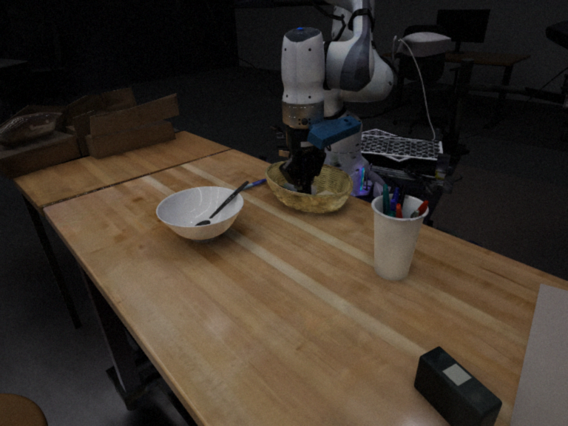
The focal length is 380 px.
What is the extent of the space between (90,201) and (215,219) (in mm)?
371

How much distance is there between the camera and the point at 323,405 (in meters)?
0.47

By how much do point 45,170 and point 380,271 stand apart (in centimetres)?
105.4

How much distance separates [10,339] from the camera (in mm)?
1812

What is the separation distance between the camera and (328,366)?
1.708 ft

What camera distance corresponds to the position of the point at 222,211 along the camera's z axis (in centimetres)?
84.4

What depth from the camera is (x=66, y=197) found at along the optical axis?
100.1cm

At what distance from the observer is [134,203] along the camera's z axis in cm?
96.1

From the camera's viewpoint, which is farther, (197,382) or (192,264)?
(192,264)

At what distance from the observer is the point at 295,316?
23.75 inches

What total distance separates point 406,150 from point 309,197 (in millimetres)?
684

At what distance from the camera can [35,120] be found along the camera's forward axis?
116.7cm

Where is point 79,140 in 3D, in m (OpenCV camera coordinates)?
(-0.662, -0.236, 1.241)

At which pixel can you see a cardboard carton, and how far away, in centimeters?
[91,123], 119.1 centimeters

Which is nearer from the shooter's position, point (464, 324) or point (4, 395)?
point (464, 324)

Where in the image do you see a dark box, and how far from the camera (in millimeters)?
(475,408), 400 millimeters

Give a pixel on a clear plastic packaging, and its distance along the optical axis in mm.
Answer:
(18, 132), 1143 mm

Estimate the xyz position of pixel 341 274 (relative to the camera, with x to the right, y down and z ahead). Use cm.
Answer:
(10.4, 11.0, 69.4)

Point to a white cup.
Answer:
[403, 239]

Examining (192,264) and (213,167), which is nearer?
(192,264)

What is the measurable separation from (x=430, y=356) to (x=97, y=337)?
176.2cm
